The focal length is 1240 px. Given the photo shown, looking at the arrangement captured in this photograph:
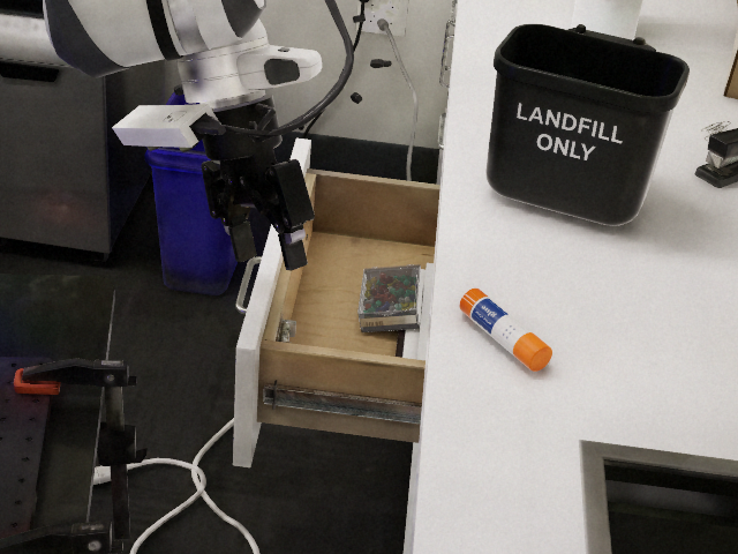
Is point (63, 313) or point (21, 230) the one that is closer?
point (63, 313)

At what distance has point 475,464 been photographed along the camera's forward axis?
1011 millimetres

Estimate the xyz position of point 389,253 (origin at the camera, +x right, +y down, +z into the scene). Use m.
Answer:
(0.025, -0.029, 1.540)

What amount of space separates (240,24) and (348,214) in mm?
532

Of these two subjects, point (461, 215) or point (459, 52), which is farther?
point (459, 52)

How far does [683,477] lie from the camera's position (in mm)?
1055

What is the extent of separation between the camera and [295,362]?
1238 mm

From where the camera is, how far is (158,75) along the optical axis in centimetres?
283.7

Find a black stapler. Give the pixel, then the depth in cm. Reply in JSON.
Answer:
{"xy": [728, 154], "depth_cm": 140.7}

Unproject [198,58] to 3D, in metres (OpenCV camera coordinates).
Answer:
(-0.154, -0.198, 1.119)

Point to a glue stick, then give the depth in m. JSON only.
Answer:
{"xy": [499, 330], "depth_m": 1.131}

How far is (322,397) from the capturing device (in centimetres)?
125.7

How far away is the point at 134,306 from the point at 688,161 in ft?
4.64

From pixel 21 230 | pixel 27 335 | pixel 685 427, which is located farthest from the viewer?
pixel 21 230

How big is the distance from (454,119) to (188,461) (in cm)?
97.4

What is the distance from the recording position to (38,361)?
1.16m

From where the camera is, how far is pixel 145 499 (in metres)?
2.13

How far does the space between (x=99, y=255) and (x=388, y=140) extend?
30.51 inches

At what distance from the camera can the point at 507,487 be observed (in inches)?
39.09

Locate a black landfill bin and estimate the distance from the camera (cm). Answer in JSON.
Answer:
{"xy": [572, 89], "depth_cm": 124.0}
